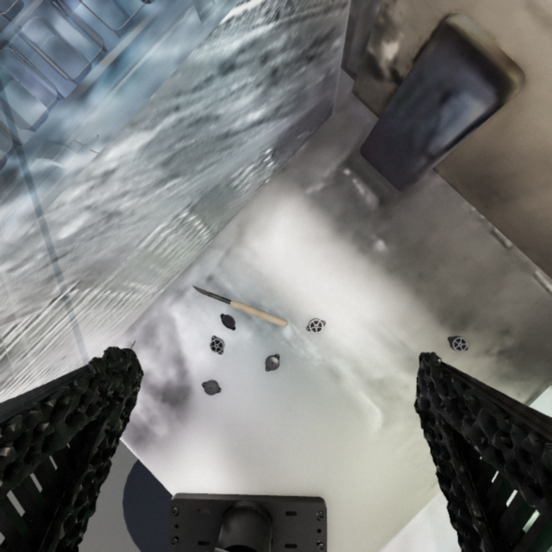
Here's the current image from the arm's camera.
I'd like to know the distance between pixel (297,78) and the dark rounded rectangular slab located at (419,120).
around 5.1 inches
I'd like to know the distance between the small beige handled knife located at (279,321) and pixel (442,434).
around 11.8 inches
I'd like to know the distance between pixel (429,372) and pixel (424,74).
around 11.0 inches
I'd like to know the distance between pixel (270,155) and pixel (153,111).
around 7.2 inches
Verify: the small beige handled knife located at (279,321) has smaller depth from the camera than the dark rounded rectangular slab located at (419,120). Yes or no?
no
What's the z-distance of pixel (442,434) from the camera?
around 3.2 inches
